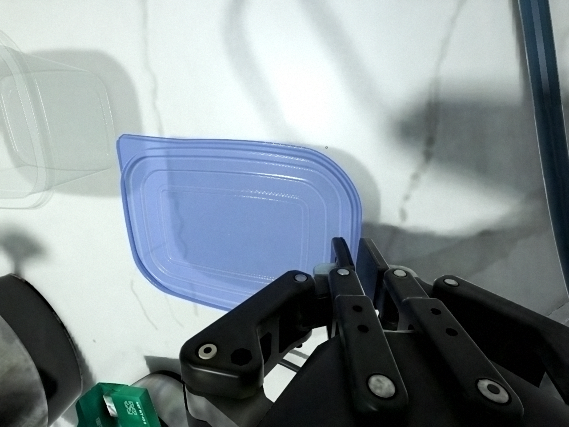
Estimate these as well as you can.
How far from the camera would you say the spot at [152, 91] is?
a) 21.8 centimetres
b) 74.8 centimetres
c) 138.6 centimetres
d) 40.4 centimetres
a)
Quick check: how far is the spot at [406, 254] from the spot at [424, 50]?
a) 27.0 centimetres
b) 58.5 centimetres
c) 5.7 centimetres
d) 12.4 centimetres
d)
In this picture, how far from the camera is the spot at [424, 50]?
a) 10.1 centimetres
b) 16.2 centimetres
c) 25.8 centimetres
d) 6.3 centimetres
b)
